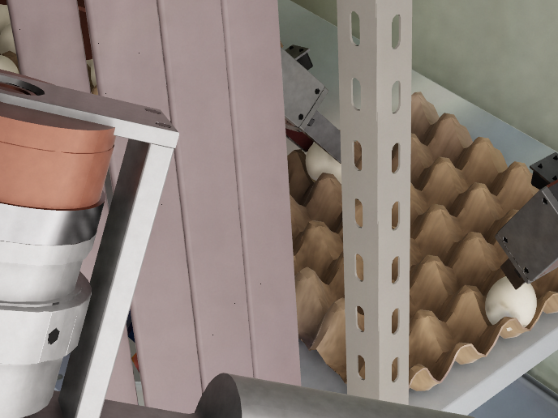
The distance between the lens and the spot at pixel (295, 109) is 4.3 ft.
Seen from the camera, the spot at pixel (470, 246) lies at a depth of 4.4 ft.
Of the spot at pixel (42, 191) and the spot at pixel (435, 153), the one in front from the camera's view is the spot at pixel (42, 191).
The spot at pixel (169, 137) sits 2.0 ft from the camera.
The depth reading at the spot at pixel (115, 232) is 2.1 ft.
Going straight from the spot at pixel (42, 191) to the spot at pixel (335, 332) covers 2.4 ft.
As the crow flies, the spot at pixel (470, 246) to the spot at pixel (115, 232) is 2.4 ft.
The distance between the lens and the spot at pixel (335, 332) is 4.2 ft.
